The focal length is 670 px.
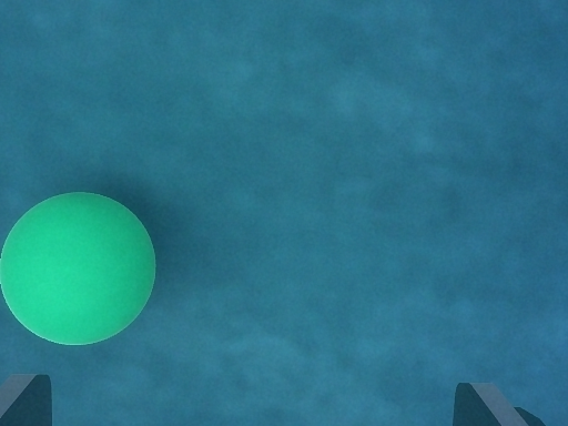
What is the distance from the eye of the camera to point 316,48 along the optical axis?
302mm

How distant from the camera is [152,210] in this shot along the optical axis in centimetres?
31.1

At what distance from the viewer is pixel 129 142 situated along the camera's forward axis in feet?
1.003

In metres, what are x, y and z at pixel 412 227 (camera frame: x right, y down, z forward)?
(0.060, 0.007, 0.316)

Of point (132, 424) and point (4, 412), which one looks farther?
point (132, 424)

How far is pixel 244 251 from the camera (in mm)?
315

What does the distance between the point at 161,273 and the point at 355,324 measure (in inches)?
3.75

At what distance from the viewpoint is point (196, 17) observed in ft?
0.979

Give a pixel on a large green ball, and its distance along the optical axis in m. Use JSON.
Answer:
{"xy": [48, 270], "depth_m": 0.251}

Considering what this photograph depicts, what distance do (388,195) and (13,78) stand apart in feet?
0.582

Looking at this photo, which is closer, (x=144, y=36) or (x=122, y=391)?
(x=144, y=36)

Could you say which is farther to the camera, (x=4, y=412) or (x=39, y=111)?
(x=39, y=111)

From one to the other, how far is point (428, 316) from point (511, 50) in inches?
5.08

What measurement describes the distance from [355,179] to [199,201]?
0.239ft

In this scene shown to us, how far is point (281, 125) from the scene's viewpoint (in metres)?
0.307

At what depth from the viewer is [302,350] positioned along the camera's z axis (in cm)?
32.3

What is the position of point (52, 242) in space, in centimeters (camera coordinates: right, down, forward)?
(-8.7, 1.1, 25.4)

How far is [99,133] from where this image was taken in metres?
0.305
